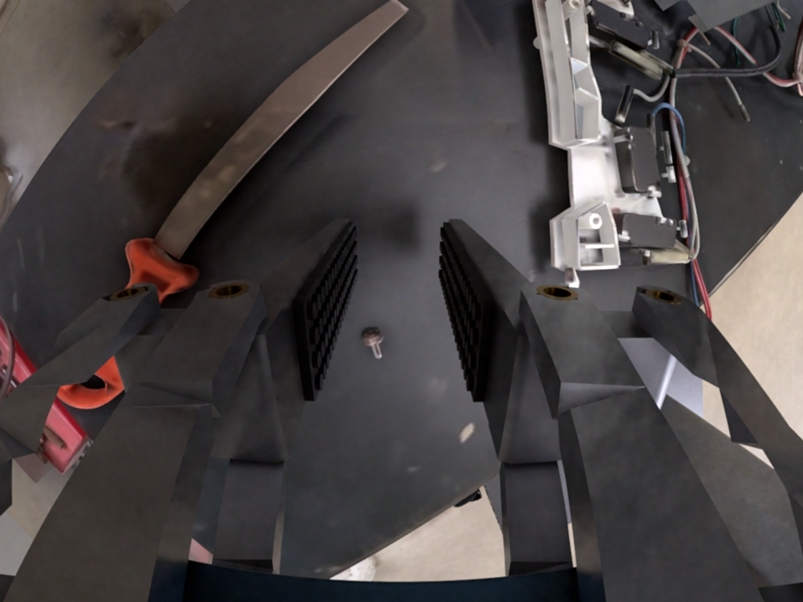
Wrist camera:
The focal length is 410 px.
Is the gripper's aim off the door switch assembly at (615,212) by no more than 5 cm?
no
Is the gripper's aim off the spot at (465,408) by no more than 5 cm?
no
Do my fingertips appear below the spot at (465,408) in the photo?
No.
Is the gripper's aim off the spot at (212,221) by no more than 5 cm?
no
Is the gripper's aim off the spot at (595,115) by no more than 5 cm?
no
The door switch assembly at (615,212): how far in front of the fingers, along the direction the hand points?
Something like 2.6 cm.
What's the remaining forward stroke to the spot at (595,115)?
Approximately 2.2 cm.
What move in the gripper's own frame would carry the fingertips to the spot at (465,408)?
You'd move 2.9 cm to the right, 8.1 cm down and 2.3 cm forward.
